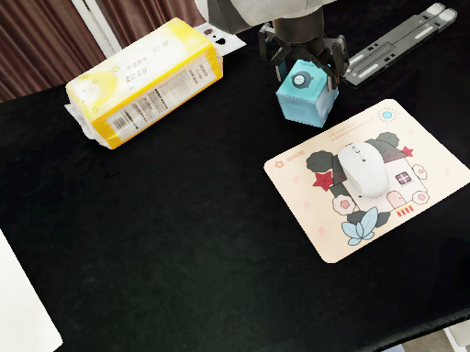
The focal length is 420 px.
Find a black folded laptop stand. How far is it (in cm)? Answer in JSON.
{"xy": [437, 15], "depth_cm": 84.8}
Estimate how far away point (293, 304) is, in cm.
56.2
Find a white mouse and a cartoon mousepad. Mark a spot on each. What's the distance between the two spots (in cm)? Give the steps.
White mouse: pixel (360, 169), depth: about 63.4 cm
Cartoon mousepad: pixel (423, 172), depth: about 65.0 cm
Offset across the image: about 10.0 cm
Depth offset = 65.0 - 63.4 = 1.6 cm
Straight-line distance = sqrt(offset across the image^2 + depth offset^2) = sqrt(10.0^2 + 1.6^2) = 10.1 cm
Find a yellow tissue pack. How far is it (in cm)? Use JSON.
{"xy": [115, 101], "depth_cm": 72.8}
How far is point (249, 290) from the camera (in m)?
0.58
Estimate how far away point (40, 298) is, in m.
0.62
